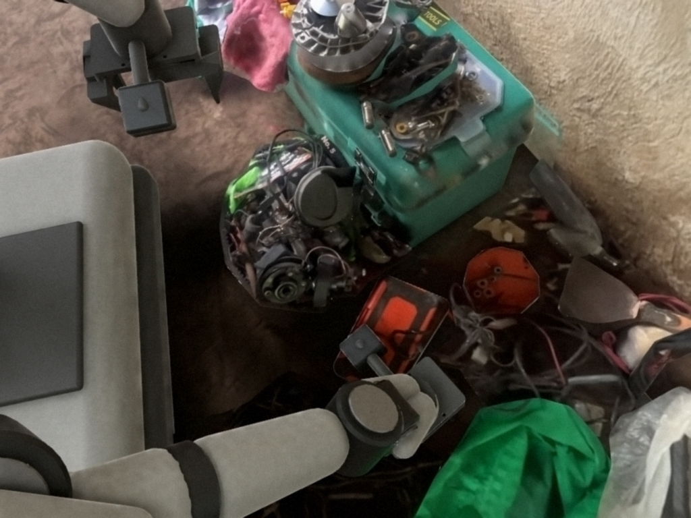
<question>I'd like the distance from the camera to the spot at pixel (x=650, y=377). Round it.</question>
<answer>approx. 0.68 m</answer>
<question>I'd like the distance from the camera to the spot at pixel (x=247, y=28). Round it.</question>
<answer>approx. 0.79 m</answer>
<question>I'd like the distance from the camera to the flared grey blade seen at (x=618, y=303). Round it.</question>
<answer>approx. 0.74 m</answer>
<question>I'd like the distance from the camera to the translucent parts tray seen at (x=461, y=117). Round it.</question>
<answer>approx. 0.68 m</answer>
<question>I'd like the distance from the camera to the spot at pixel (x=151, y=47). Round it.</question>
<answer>approx. 0.54 m</answer>
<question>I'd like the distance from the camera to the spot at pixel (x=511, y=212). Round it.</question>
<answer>approx. 0.86 m</answer>
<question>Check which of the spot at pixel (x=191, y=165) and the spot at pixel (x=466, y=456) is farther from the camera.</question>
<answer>the spot at pixel (x=191, y=165)</answer>
